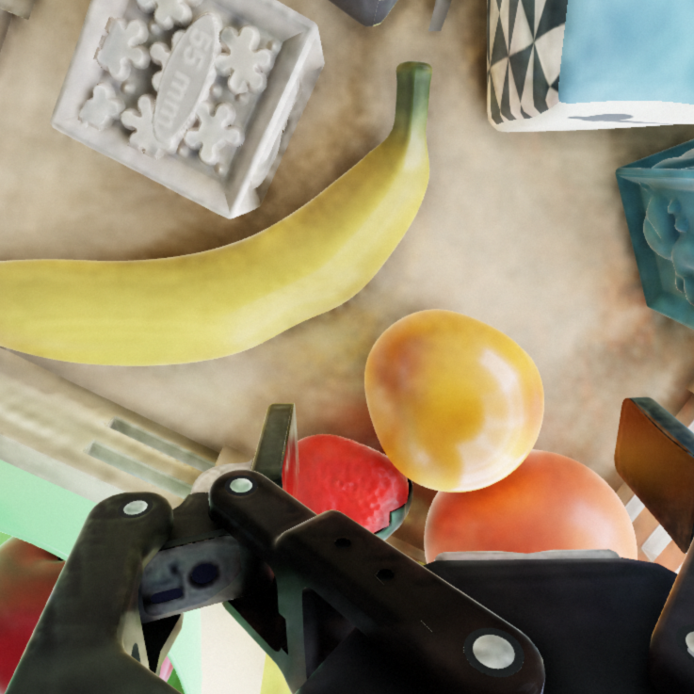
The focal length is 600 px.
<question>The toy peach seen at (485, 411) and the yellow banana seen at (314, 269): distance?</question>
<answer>Around 2.7 inches</answer>
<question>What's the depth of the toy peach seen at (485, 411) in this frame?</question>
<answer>Around 6.9 inches</answer>
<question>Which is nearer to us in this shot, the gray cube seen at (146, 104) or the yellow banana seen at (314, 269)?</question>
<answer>The gray cube</answer>
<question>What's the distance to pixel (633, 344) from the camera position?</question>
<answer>Around 9.1 inches</answer>
